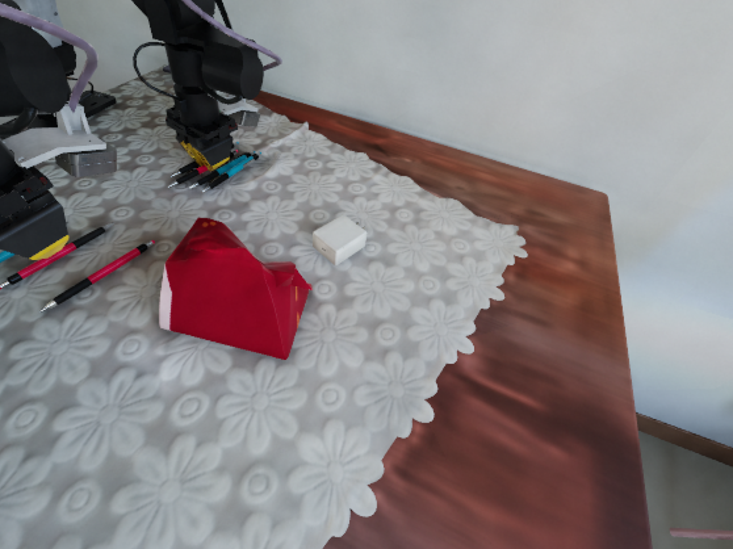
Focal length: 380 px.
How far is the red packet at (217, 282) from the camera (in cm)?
41.6
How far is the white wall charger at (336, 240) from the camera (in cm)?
52.2
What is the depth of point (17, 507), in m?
0.305
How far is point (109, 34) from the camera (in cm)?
97.8
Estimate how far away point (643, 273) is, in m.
0.828
